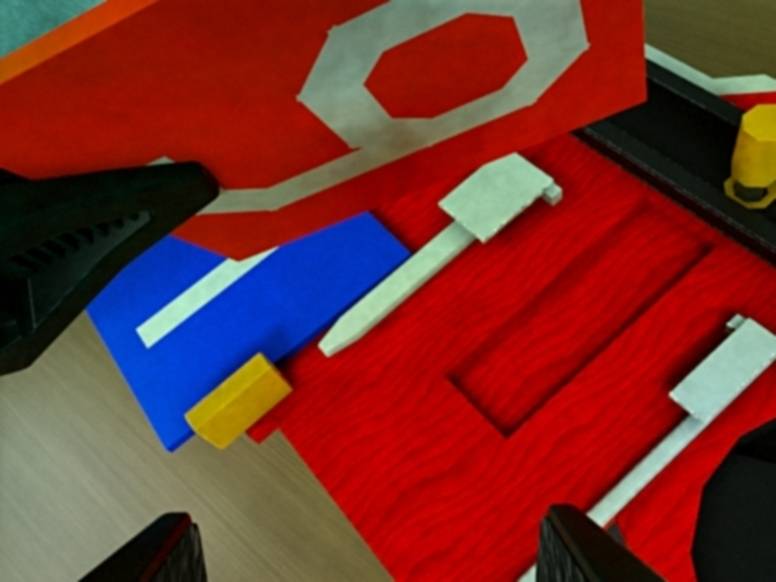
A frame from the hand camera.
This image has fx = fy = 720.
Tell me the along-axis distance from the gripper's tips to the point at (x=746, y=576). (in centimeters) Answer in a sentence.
Looking down the gripper's axis, the fingertips are behind the point at (x=746, y=576) by 9.6 cm.

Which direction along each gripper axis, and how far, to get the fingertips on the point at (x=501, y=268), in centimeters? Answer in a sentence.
In the gripper frame, the offset from the fingertips to the point at (x=501, y=268) is 5.0 cm to the right, 4.7 cm down and 19.8 cm forward.

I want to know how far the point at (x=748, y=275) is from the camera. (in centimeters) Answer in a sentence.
Looking through the camera, the point at (x=748, y=275) is about 25.9 cm away.

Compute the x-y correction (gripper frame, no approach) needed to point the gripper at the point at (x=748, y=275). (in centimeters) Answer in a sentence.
In the end effector's frame, pointing the fingers straight at the point at (x=748, y=275) calls for a shift of 13.5 cm to the right and 3.9 cm down.

